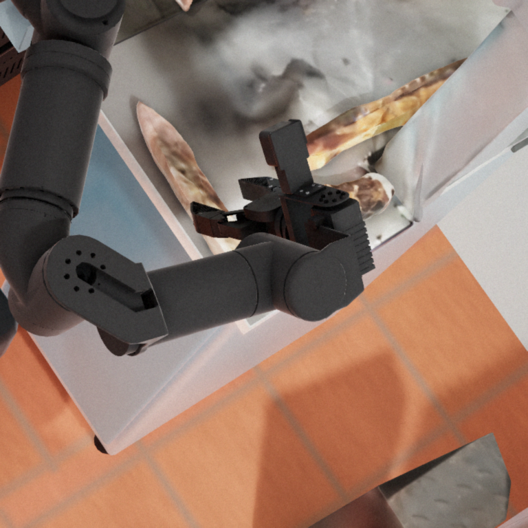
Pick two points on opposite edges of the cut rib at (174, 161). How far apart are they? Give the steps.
Actual span ~ 4.8 cm
Edges: (160, 170), (192, 150)
Apparent span = sqrt((192 - 160)**2 + (170 - 150)**2) = 38 px
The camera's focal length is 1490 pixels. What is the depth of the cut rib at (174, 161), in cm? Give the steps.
Depth = focal length * actual span / apparent span = 1490 * 4.8 / 38 = 188.2 cm
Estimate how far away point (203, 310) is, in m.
1.52
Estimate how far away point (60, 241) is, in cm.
142.2
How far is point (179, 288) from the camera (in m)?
1.51
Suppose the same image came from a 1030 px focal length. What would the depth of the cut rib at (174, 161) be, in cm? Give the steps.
Depth = focal length * actual span / apparent span = 1030 * 4.8 / 38 = 130.1 cm
